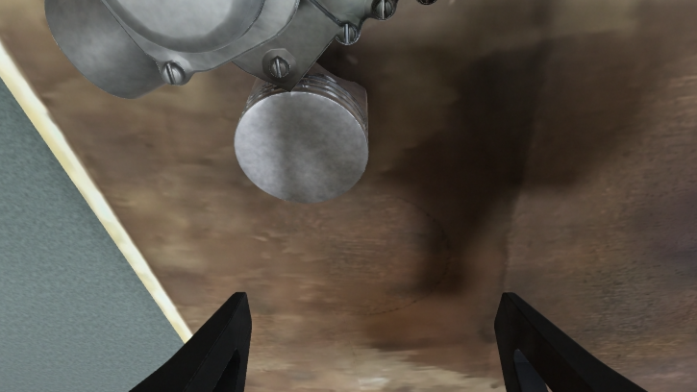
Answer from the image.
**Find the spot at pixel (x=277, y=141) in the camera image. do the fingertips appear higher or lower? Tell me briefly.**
The fingertips are lower in the camera image.

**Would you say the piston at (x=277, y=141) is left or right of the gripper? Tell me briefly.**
Relative to the gripper, the piston at (x=277, y=141) is on the left.

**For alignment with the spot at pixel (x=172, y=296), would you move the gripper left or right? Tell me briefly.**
In this image, the spot at pixel (x=172, y=296) sits on the gripper's left.

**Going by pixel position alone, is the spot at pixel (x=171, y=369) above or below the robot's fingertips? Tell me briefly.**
In the image, the spot at pixel (x=171, y=369) is below the robot's fingertips.

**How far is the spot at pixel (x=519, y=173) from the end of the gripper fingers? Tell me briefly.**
From the end effector fingertips to the spot at pixel (x=519, y=173) it is 5.3 inches.

